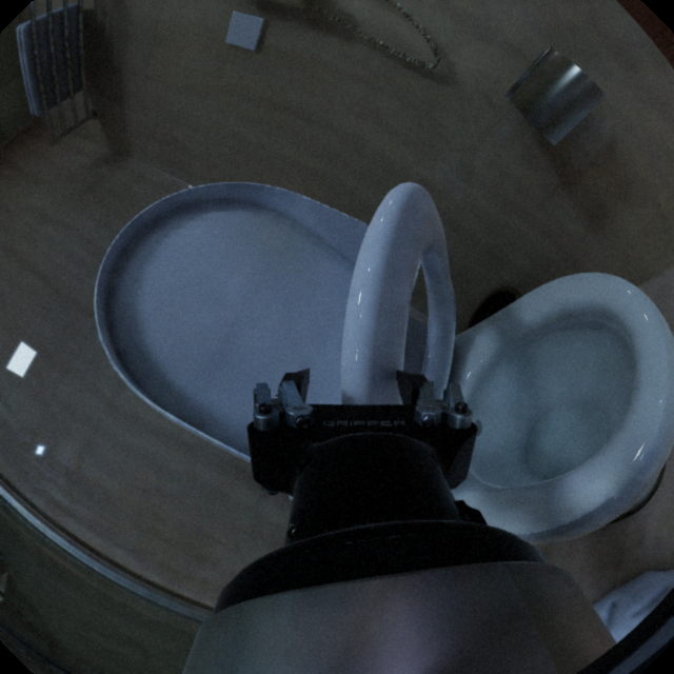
(1) TCP to the spot at [139, 290], side/vertical/depth components?
Solution: Left: 30.6 cm, up: 6.4 cm and forward: 17.7 cm
(2) Okay so which is closer to the fingers, the spot at [347, 294] or the spot at [487, 383]?
Solution: The spot at [347, 294]
